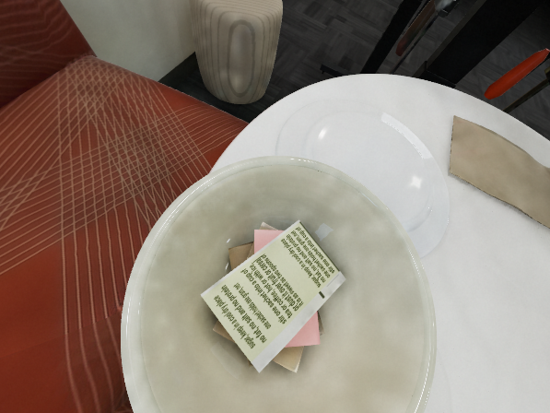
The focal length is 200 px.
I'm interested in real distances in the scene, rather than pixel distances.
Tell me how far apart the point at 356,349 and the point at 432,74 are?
0.57 meters

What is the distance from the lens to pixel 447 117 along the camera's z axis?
0.883 feet

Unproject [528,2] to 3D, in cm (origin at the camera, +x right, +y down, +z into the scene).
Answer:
(40.7, -32.6, 31.4)

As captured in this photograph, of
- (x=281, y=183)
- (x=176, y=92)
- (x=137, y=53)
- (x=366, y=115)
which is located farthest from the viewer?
(x=137, y=53)

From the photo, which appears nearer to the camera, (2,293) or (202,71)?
(2,293)

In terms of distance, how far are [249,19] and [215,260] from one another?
41.24 inches

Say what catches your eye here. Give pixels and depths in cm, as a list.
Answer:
- brown napkin (537, 184): 24.7 cm
- pink sweetener packet (305, 338): 10.3 cm
- beige rounded block (249, 40): 87.5 cm
- green sweetener packet (277, 271): 11.3 cm

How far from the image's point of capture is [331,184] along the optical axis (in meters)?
0.12

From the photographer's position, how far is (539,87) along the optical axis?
321mm

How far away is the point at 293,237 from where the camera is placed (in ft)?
0.41

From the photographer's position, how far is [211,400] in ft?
0.28

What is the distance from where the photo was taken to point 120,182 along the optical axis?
419mm

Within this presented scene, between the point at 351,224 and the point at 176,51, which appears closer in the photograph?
the point at 351,224

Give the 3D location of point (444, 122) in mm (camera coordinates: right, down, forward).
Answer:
(226, -112, 264)

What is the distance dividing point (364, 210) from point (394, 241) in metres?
0.02

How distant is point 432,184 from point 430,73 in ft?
1.32

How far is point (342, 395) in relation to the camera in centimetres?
9.6

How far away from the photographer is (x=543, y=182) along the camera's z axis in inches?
9.88
